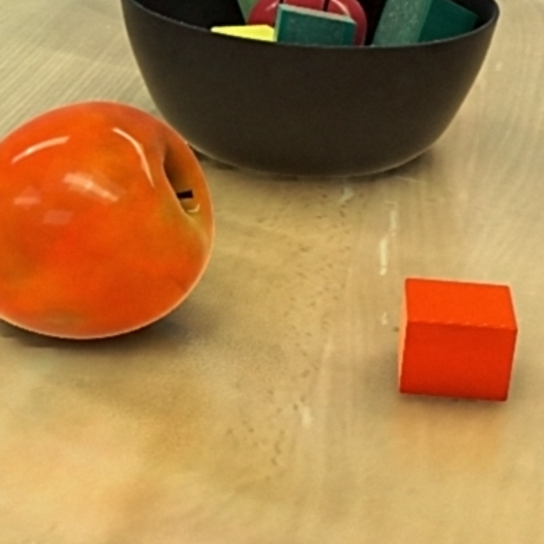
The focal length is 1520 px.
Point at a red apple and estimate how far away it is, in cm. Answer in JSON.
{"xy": [111, 208], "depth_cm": 47.8}
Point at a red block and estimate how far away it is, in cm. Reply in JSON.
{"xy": [454, 360], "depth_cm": 49.7}
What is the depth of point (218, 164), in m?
0.677
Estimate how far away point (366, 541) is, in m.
0.430
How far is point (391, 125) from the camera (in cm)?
64.7
